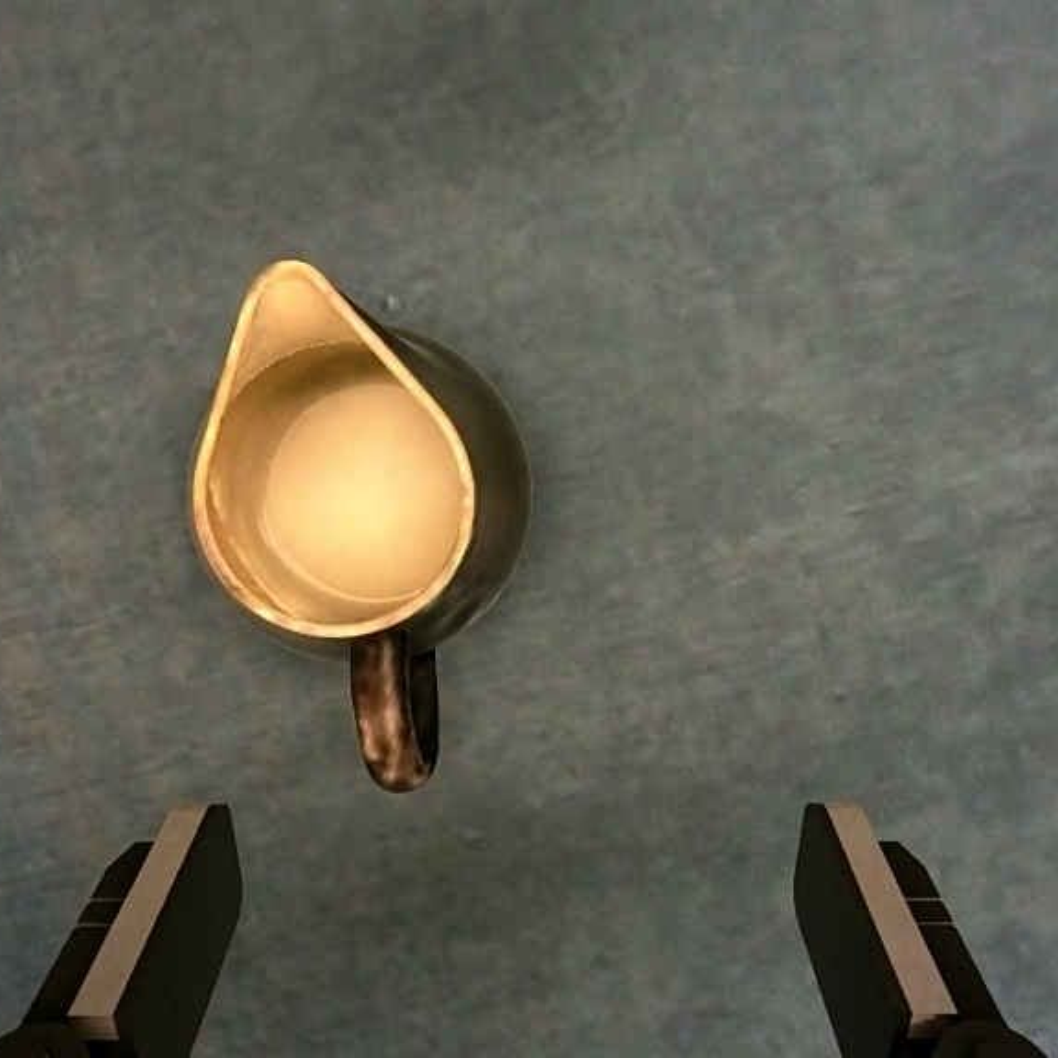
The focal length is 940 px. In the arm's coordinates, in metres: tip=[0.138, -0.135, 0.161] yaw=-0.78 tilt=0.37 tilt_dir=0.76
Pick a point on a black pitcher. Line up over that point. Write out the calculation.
Black pitcher: pixel (388, 427)
Going straight down, the gripper lands at: (518, 660)
Gap right in the image ≈ -0.038 m
Gap up in the image ≈ 0.068 m
Image right, in the arm's axes = (cos(yaw), sin(yaw)) = (cos(-0.78), sin(-0.78)) = (0.711, -0.703)
Image up, in the arm's axes = (-sin(yaw), cos(yaw)) = (0.703, 0.711)
Move = gap right · image right + gap up · image up = -0.038 · (0.711, -0.703) + 0.068 · (0.703, 0.711) = (0.021, 0.075) m
New position = tip + move = (0.138, -0.135) + (0.021, 0.075) = (0.159, -0.060) m
Length of the move = √(0.021² + 0.075²) = 0.078 m
Lined up already (within 0.02 m)? 0.078 ≥ 0.02, so no
